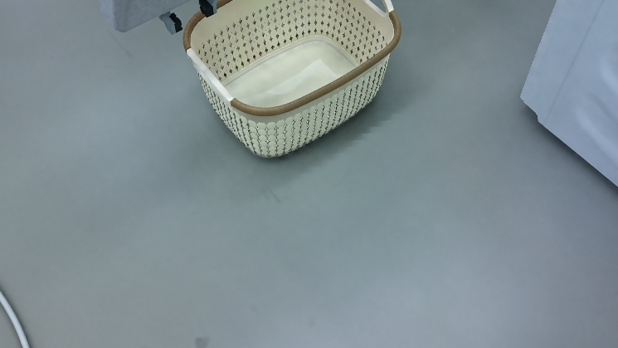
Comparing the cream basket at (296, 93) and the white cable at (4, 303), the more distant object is the cream basket.
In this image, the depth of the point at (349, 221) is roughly 97.1 centimetres.
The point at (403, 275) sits 92.6 centimetres from the camera.
